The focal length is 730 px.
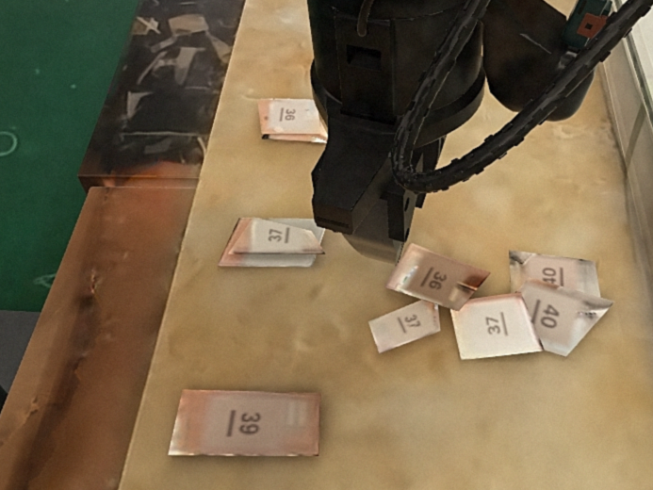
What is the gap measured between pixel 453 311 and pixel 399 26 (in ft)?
0.634

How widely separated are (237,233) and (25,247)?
40.44 inches

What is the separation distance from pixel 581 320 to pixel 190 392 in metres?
0.204

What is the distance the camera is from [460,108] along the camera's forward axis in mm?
278

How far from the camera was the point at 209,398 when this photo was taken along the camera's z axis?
37.3 cm

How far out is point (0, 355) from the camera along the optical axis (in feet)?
3.846

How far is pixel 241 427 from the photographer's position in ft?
1.192

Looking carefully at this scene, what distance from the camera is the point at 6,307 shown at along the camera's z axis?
1.277 m

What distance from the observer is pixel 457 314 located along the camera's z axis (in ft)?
1.288

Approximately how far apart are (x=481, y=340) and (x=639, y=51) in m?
0.199

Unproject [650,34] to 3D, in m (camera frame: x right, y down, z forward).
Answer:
(0.200, -0.129, 0.420)

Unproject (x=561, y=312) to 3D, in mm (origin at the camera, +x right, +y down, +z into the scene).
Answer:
(127, 36, 387)

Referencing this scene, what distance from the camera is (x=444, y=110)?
0.276 m

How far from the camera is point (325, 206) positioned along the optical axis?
263 mm
